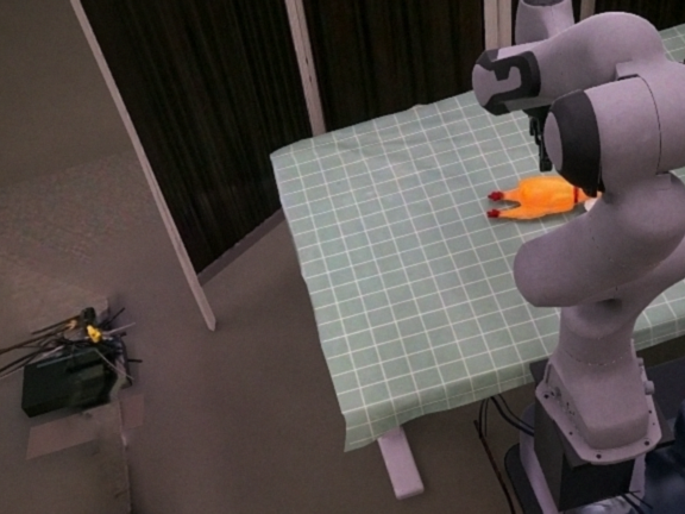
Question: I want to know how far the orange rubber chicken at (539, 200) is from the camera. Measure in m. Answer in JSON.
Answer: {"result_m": 1.84}

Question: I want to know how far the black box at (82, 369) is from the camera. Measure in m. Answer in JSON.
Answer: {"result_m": 2.63}

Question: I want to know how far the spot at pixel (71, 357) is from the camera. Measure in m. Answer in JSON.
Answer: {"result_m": 2.66}

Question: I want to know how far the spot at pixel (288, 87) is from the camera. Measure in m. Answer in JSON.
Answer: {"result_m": 2.44}

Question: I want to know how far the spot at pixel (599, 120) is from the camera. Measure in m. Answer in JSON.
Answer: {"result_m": 1.03}

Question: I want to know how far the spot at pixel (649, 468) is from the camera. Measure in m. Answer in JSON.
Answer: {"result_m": 1.74}

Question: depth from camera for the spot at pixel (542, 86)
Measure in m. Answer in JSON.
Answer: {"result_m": 1.25}

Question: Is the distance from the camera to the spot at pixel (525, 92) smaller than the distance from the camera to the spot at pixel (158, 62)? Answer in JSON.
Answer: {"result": true}

